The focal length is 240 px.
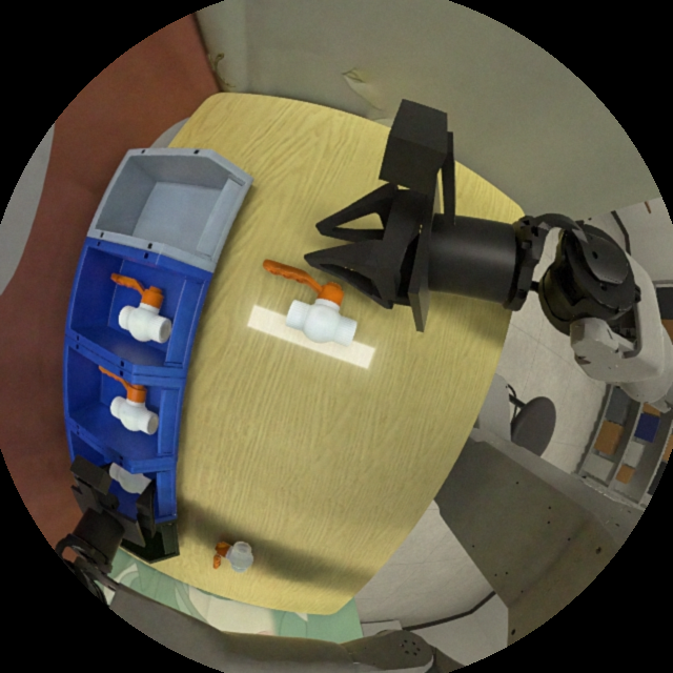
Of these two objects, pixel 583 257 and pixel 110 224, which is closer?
pixel 583 257

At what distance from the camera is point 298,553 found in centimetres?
29.7

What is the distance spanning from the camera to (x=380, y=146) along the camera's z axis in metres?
0.27

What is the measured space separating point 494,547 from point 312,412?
36.4cm

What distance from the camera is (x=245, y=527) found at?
284 millimetres

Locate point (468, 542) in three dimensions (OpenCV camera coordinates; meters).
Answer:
(0.226, 0.353, 0.269)

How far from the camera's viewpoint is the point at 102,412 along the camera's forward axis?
22.5 cm

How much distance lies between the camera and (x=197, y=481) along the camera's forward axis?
272mm

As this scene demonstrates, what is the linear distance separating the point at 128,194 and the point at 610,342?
491 millimetres

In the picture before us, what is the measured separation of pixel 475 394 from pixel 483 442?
5.67 inches

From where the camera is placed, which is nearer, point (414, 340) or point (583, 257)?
point (583, 257)

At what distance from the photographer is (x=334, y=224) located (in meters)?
0.19

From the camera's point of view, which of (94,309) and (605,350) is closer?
(605,350)

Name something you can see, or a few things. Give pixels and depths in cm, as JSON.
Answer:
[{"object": "white ball valve", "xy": [138, 318], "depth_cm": 21.1}]

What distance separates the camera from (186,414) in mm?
266

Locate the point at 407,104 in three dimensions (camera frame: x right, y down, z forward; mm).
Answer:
(32, -104, 71)

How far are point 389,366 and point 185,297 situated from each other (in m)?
0.25

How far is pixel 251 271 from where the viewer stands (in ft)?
0.87
